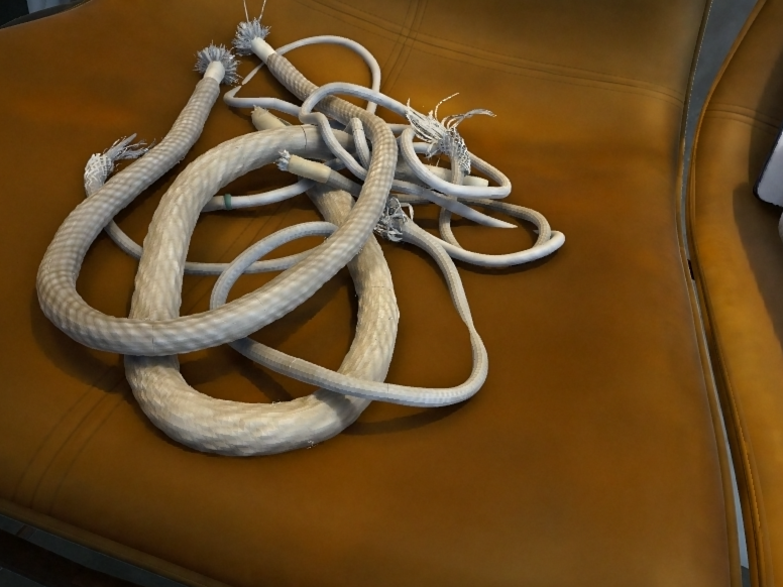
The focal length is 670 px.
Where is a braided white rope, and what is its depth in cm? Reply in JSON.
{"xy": [104, 333], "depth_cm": 23.7}
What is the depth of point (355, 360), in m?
0.259
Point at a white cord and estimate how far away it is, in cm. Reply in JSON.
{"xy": [414, 116], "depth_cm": 39.4}
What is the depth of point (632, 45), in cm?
46.4
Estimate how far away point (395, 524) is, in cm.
22.0
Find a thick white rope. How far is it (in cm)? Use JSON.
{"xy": [198, 429], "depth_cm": 23.0}
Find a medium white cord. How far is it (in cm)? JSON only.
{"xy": [283, 362], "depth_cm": 25.2}
